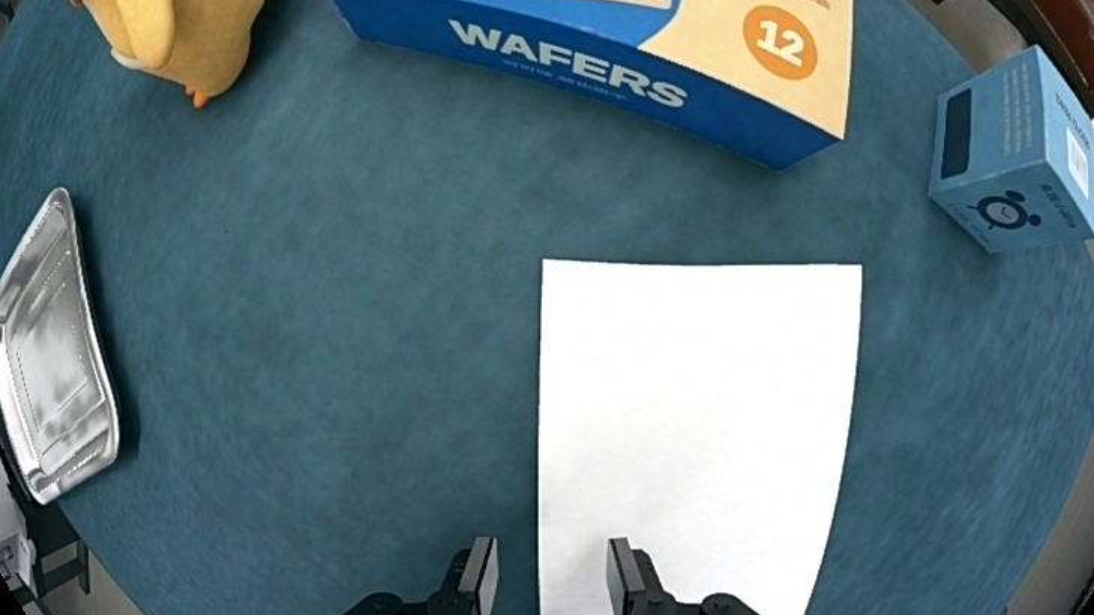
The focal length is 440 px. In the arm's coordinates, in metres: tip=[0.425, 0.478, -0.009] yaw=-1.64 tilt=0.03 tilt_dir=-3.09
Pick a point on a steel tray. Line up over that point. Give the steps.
Steel tray: at (56, 278)
Where the gripper would land: (551, 527)
Gap right in the picture ≈ -0.359 m
Gap up in the picture ≈ 0.101 m
Picture right, in the arm's axes = (cos(yaw), sin(yaw)) = (cos(-1.64), sin(-1.64)) = (-0.069, -0.998)
Picture up, in the arm's axes = (-sin(yaw), cos(yaw)) = (0.998, -0.069)
Move = gap right * picture right + gap up * picture up = -0.359 * (-0.069, -0.998) + 0.101 * (0.998, -0.069) = (0.126, 0.351) m
Target = tip + move = (0.425, 0.478) + (0.126, 0.351) = (0.551, 0.829) m
Length of the move = sqrt(0.126^2 + 0.351^2) = 0.373 m
Lined up to begin with (within 0.02 m)? 0.373 >= 0.02, so no
